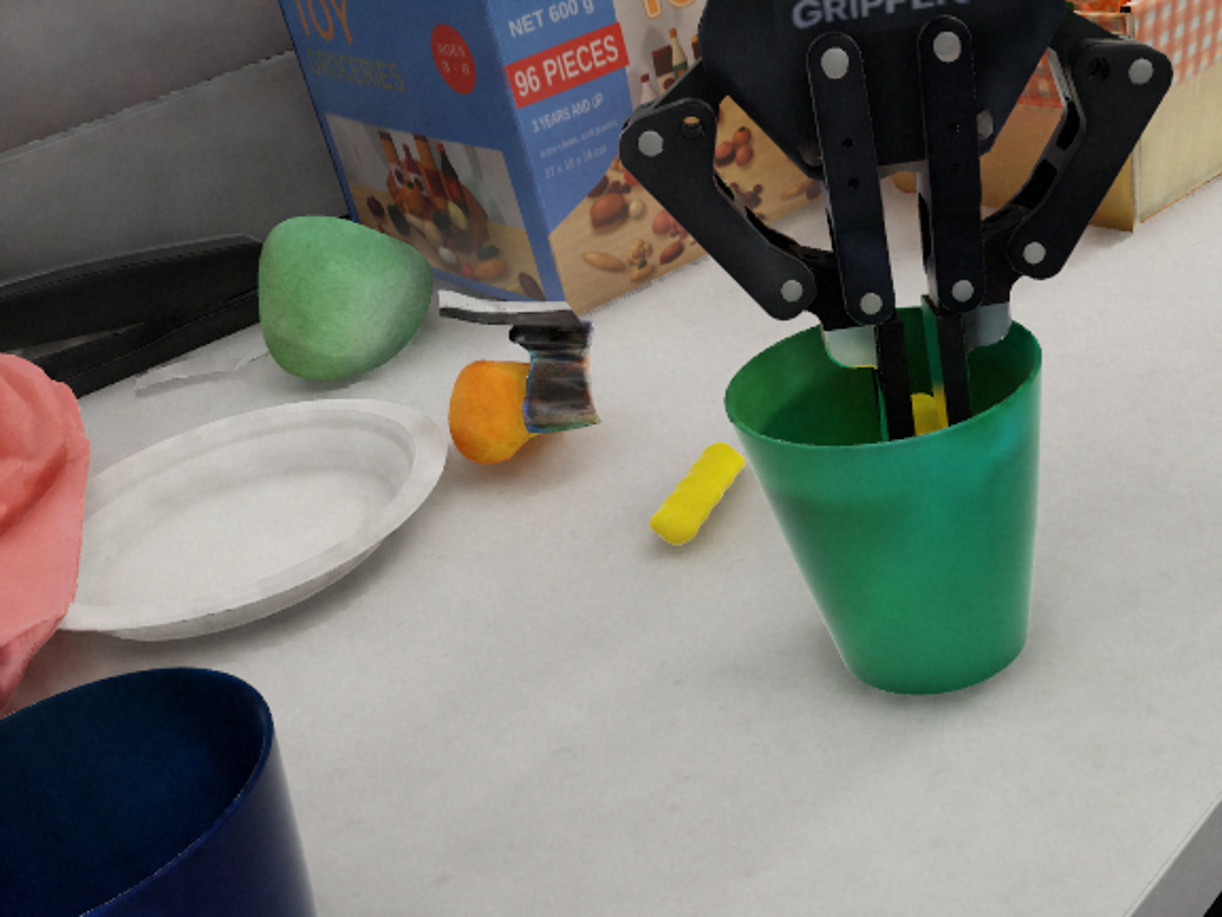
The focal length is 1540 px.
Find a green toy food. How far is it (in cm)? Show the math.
Location: (323, 298)
Edge pixels: (277, 225), (285, 371)
Span in pixels = √((285 − 277)² + (371 − 225)²) = 146 px
Actual span ≈ 6.2 cm
Depth = focal length × actual span / span in pixels = 1540 × 6.2 / 146 = 65.4 cm
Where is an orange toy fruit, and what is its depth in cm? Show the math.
Location: (480, 429)
Edge pixels: (456, 378), (589, 368)
Span in pixels = √((589 − 456)² + (378 − 368)²) = 133 px
Actual span ≈ 4.7 cm
Depth = focal length × actual span / span in pixels = 1540 × 4.7 / 133 = 54.4 cm
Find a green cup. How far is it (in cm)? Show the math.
Location: (917, 589)
Edge pixels: (772, 512), (1039, 506)
Span in pixels = √((1039 − 772)² + (512 − 506)²) = 267 px
Actual span ≈ 6.7 cm
Depth = focal length × actual span / span in pixels = 1540 × 6.7 / 267 = 38.6 cm
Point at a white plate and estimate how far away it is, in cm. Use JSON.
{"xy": [312, 495], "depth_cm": 57.0}
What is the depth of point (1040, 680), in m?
0.397
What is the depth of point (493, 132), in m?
0.655
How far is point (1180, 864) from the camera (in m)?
0.337
